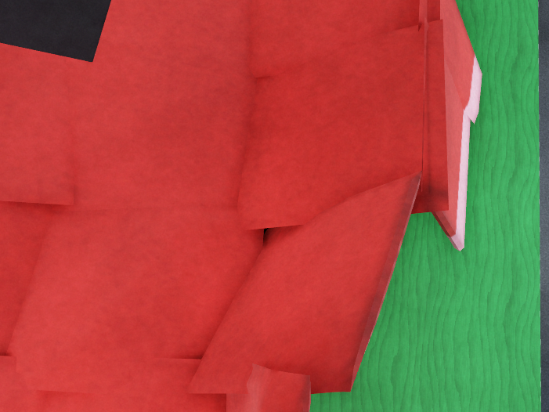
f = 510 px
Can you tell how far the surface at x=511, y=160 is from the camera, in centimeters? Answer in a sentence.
The camera is separated from the surface at x=511, y=160 by 26.3 cm.

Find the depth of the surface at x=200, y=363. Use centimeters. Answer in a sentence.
Relative to the camera, the surface at x=200, y=363 sits at a depth of 18.6 cm.

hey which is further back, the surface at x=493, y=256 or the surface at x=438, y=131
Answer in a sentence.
Of the surface at x=493, y=256 and the surface at x=438, y=131, the more distant from the viewpoint is the surface at x=493, y=256.

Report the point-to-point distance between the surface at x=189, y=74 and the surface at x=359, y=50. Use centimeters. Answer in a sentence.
The distance from the surface at x=189, y=74 to the surface at x=359, y=50 is 7.3 cm.

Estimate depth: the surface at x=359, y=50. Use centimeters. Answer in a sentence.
Looking through the camera, the surface at x=359, y=50 is about 21.6 cm away.

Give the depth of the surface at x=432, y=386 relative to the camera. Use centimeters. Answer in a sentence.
The surface at x=432, y=386 is at a depth of 22.5 cm.

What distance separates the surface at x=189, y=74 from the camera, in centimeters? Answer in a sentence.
From the look of it, the surface at x=189, y=74 is 22.8 cm from the camera.

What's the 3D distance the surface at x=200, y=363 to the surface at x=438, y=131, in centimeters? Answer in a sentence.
Between the surface at x=200, y=363 and the surface at x=438, y=131, the distance is 12.1 cm.

